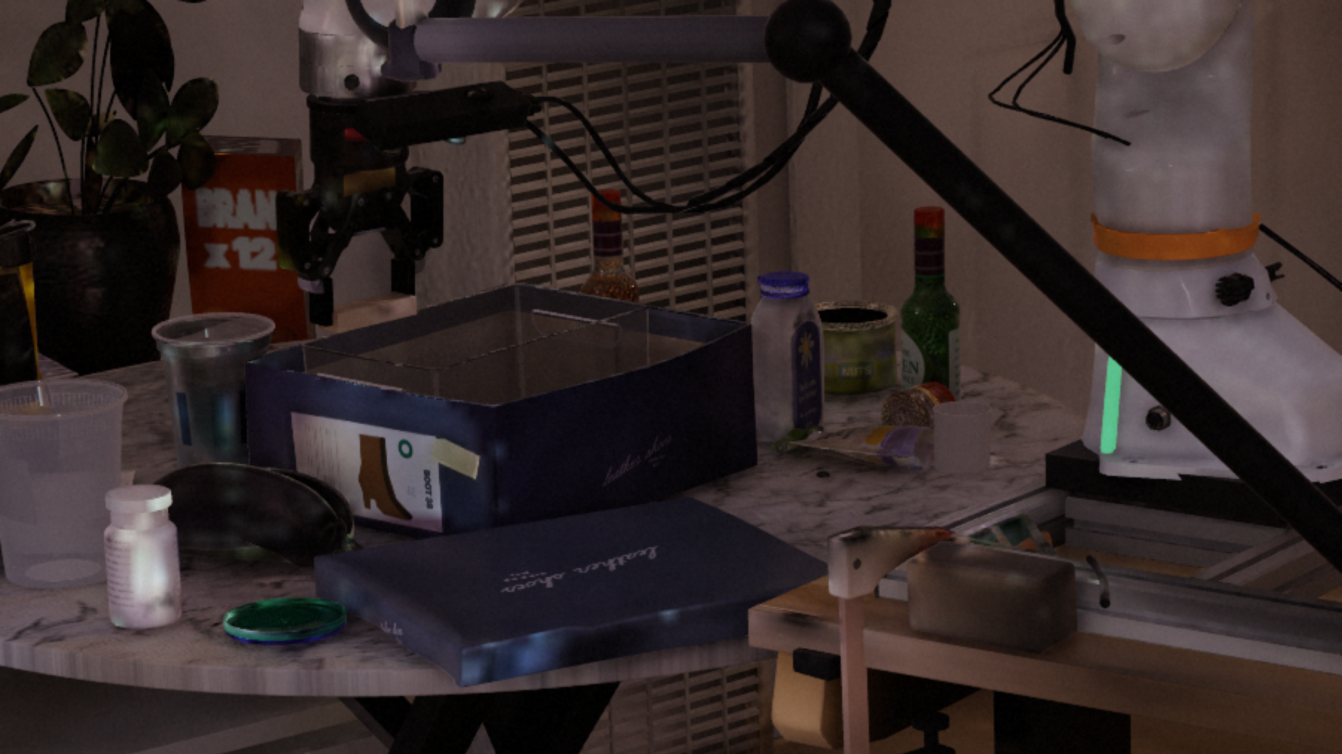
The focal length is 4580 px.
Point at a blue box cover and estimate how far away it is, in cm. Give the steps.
Position in the image: (601, 559)
Edge pixels: (373, 624), (809, 554)
Size in the image = √((809 − 373)² + (624 − 554)²) = 442 px
True size ≈ 32.1 cm
Depth = focal length × true size / size in the image = 4580 × 32.1 / 442 = 332.6 cm
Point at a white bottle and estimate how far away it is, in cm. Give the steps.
Position in the image: (142, 552)
Edge pixels: (139, 513), (147, 628)
Size in the image = √((147 − 139)² + (628 − 513)²) = 115 px
True size ≈ 8.5 cm
Depth = focal length × true size / size in the image = 4580 × 8.5 / 115 = 338.5 cm
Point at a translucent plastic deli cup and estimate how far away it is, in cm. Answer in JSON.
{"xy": [61, 443], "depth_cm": 338.6}
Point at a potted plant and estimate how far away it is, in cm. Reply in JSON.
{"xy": [87, 246], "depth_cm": 418.1}
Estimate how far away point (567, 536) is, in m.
3.39
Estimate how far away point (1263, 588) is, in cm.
303.4
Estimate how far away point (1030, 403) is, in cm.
384.4
